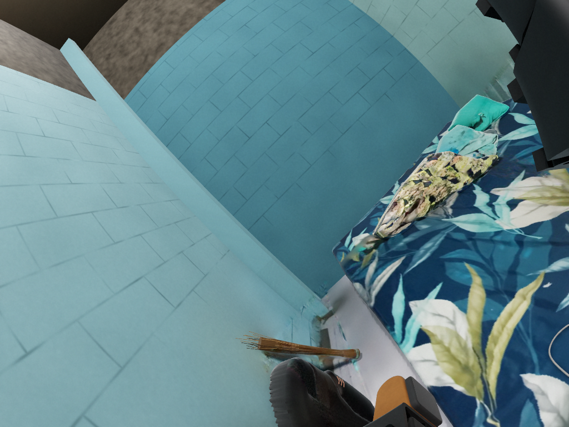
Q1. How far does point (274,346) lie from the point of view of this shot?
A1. 957 mm

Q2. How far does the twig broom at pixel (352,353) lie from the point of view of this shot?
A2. 1043 mm

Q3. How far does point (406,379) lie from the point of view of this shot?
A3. 84 mm

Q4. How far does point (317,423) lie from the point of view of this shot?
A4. 489 mm

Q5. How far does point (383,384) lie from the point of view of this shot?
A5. 93 mm

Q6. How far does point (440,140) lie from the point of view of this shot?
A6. 1199 mm

